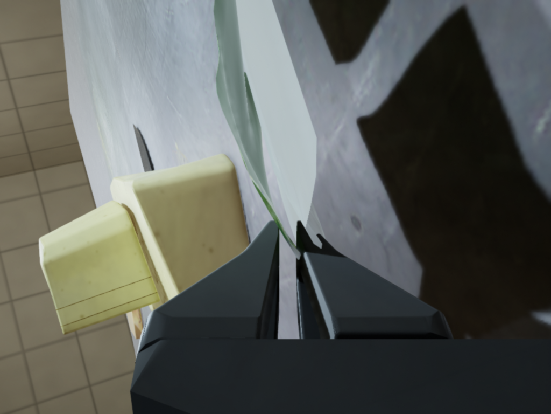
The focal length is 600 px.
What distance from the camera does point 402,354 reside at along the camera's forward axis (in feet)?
0.304

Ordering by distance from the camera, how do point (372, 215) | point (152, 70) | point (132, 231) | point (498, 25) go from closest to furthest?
point (498, 25) < point (372, 215) < point (132, 231) < point (152, 70)

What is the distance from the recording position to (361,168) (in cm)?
20.7

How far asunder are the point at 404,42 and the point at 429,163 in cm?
3.4

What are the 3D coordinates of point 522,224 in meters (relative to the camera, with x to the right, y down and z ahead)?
(0.058, 0.004, 0.142)

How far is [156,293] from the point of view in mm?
387

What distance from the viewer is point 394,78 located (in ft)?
0.578

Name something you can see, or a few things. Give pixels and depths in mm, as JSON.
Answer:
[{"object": "knife", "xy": [142, 152], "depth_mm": 597}, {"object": "plastic packet", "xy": [238, 92], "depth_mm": 145}]

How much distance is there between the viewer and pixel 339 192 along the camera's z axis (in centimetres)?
22.7

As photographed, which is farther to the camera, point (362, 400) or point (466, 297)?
point (466, 297)

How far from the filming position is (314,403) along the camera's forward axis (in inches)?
3.46

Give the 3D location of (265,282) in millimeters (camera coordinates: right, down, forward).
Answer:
(-2, 14, 116)

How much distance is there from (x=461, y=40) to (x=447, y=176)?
0.037 meters

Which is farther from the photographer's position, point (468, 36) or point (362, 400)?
point (468, 36)

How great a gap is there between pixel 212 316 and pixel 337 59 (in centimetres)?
13.0

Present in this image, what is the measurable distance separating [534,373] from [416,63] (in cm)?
9.9

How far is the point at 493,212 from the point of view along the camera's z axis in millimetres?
151

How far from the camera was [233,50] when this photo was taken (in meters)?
0.138
